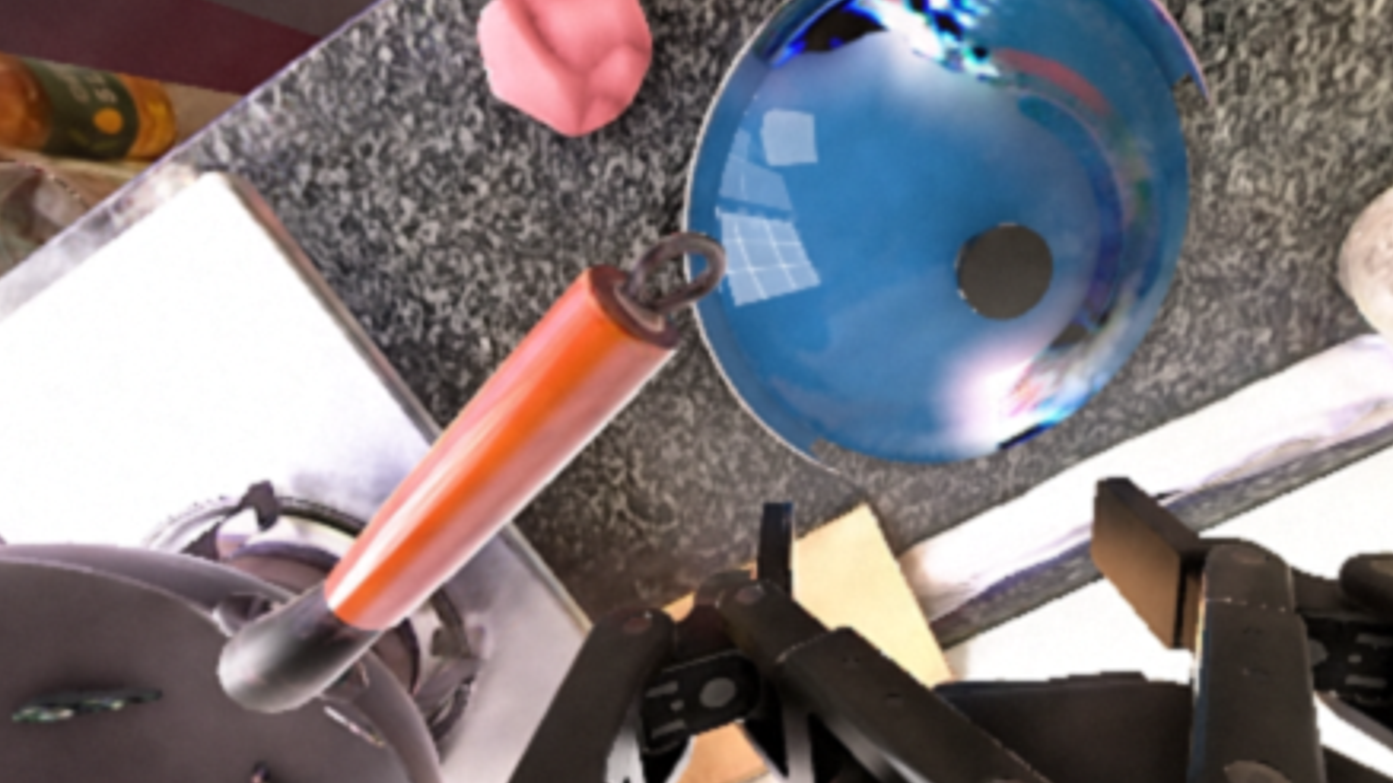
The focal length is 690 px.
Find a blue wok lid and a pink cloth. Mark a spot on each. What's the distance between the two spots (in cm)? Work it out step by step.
Blue wok lid: pixel (901, 176), depth ≈ 36.1 cm
Pink cloth: pixel (567, 33), depth ≈ 36.5 cm
Offset across the image ≈ 19.2 cm
Depth offset = 36.5 - 36.1 = 0.4 cm
Straight-line distance = √(offset across the image² + depth offset²) = √(19.2² + 0.4²) = 19.2 cm
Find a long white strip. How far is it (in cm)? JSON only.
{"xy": [1235, 431], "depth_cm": 45.1}
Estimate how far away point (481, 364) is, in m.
0.45
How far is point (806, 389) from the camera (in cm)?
44.0
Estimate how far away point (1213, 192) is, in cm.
42.0
